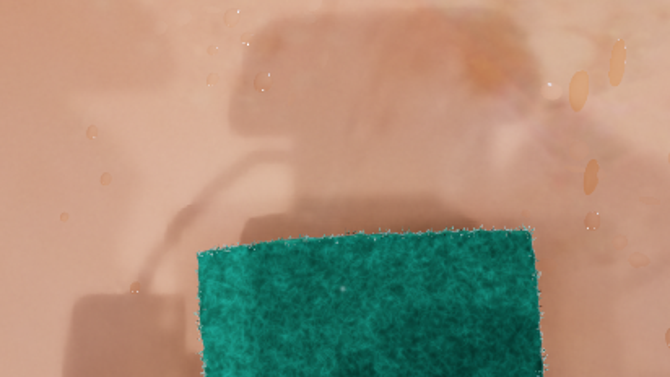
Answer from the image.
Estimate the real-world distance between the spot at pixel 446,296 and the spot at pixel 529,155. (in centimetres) 5.2 centimetres
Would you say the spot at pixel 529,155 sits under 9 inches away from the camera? yes
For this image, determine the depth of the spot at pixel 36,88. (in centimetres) 15.6 centimetres
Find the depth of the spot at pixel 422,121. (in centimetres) 14.1 centimetres
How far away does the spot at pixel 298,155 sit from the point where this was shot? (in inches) 5.6 inches
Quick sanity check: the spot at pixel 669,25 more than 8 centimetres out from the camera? yes
